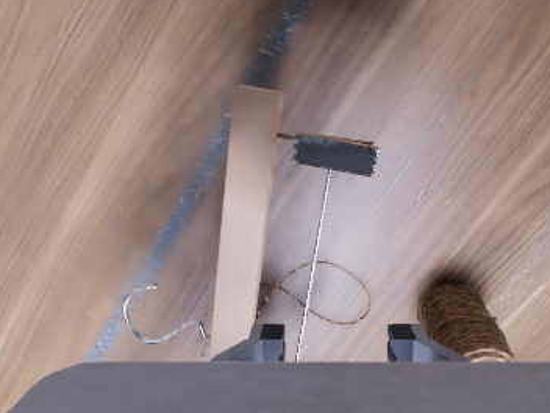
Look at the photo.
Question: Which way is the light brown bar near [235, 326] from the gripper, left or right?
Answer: Left, as far as I can tell.

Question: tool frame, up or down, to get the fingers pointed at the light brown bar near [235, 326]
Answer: It's down in the gripper's frame.

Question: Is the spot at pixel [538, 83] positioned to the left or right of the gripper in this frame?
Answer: Hmm, right.

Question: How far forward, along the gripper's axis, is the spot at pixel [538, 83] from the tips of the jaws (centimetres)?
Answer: The spot at pixel [538, 83] is 21cm ahead.

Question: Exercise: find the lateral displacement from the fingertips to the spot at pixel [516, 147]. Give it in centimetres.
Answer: 18cm right.

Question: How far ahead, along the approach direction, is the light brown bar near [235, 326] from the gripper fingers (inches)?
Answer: It's 4in.

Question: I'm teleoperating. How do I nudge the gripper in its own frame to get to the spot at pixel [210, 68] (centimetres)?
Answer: The gripper should go 11cm left, 15cm up and 21cm forward.

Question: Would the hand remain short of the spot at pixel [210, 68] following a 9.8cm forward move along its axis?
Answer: Yes

